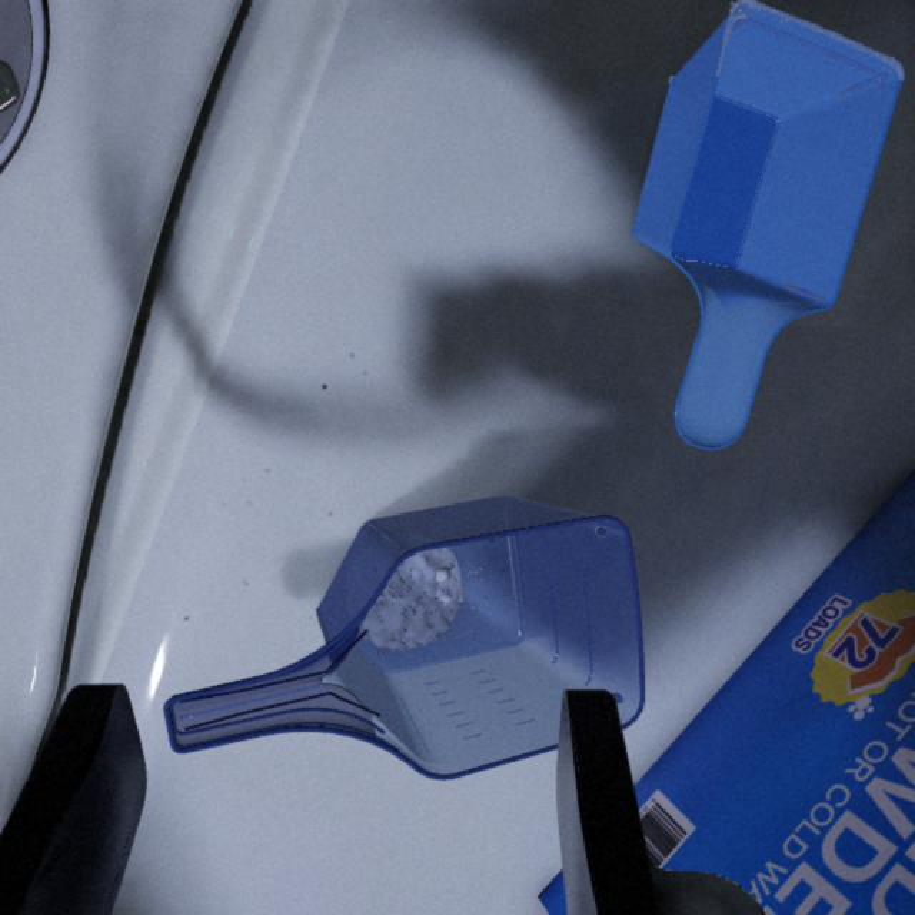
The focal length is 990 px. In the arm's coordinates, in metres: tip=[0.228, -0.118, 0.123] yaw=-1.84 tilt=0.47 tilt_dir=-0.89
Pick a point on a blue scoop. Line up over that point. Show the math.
Blue scoop: pixel (722, 196)
Spot straight below the gripper: (248, 479)
Error right in the picture ~ 0.160 m
Error up in the picture ~ 0.089 m
Picture right, in the arm's axes = (cos(yaw), sin(yaw)) = (cos(-1.84), sin(-1.84)) = (-0.266, -0.964)
Picture up, in the arm's axes = (-sin(yaw), cos(yaw)) = (0.964, -0.266)
Move = error right * picture right + error up * picture up = 0.160 * (-0.266, -0.964) + 0.089 * (0.964, -0.266) = (0.043, -0.178) m
Target = tip + move = (0.228, -0.118) + (0.043, -0.178) = (0.271, -0.296) m
Distance to move = sqrt(0.043**2 + (-0.178)**2) = 0.183 m
Lined up to begin with (within 0.02 m)? 0.183 >= 0.02, so no
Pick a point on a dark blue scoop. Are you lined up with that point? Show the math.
Dark blue scoop: pixel (511, 634)
Spot straight below the gripper: (248, 479)
Error right in the picture ~ 0.086 m
Error up in the picture ~ -0.057 m
Picture right, in the arm's axes = (cos(yaw), sin(yaw)) = (cos(-1.84), sin(-1.84)) = (-0.266, -0.964)
Picture up, in the arm's axes = (-sin(yaw), cos(yaw)) = (0.964, -0.266)
Move = error right * picture right + error up * picture up = 0.086 * (-0.266, -0.964) + (-0.057) * (0.964, -0.266) = (-0.078, -0.068) m
Target = tip + move = (0.228, -0.118) + (-0.078, -0.068) = (0.150, -0.186) m
Distance to move = sqrt((-0.078)**2 + (-0.068)**2) = 0.103 m
Lined up (within 0.02 m)? 0.103 >= 0.02, so no
